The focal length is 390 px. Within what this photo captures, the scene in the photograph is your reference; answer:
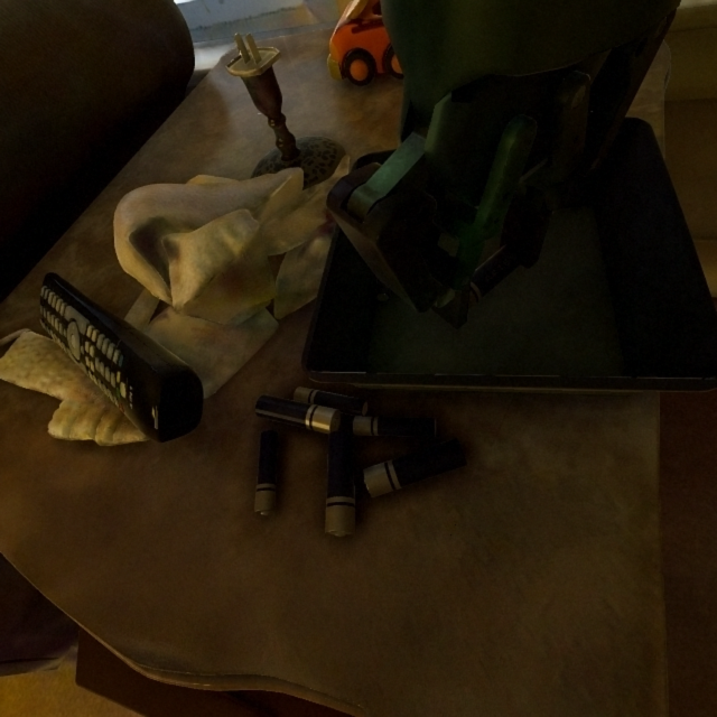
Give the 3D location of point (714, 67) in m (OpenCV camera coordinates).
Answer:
(0.455, -0.372, 0.498)

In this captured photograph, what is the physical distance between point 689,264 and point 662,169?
6.3 centimetres

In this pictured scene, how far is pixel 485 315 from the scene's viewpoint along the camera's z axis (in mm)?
232

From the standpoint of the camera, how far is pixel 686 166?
0.619 metres

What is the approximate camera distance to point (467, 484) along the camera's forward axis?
190mm

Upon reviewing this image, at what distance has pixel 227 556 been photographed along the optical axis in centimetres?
20.1

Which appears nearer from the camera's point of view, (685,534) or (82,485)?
(82,485)

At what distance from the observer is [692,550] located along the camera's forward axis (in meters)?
0.604

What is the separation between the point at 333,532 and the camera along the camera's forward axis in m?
0.185

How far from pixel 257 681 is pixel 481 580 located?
0.366 feet

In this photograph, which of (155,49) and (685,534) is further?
(685,534)

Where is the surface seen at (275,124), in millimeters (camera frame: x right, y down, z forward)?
(-69, -193, 322)

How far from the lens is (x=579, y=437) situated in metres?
0.188

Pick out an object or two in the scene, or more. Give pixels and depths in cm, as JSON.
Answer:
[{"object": "pale yellow octagonal plug", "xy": [240, 66], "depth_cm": 29.3}, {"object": "battery", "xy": [483, 277], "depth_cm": 20.6}, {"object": "black remote control", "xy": [143, 401], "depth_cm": 19.7}]

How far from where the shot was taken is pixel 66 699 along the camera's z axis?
71.4 centimetres

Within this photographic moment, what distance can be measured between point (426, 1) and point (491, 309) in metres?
0.167

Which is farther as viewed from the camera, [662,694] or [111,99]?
[111,99]

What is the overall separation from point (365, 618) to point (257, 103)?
35.2 centimetres
